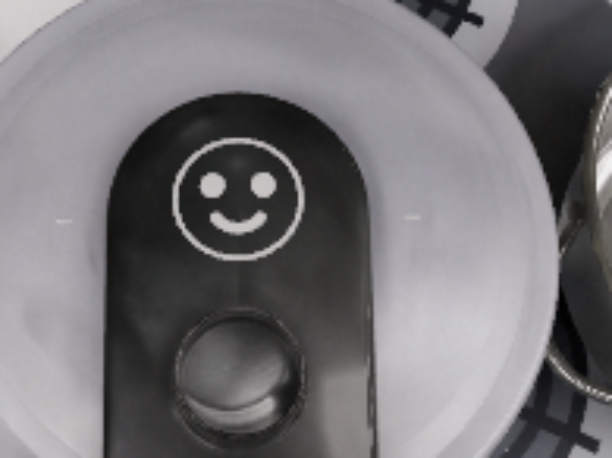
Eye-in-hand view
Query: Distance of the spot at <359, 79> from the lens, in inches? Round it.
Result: The camera is 10 inches from the spot at <359, 79>.
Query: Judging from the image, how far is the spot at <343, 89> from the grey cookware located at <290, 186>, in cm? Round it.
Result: Approximately 3 centimeters.
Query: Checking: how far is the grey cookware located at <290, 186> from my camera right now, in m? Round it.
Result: The camera is 0.24 meters from the grey cookware located at <290, 186>.
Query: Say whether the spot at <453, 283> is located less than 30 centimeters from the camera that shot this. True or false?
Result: true
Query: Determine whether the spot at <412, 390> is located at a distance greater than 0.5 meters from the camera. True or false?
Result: false
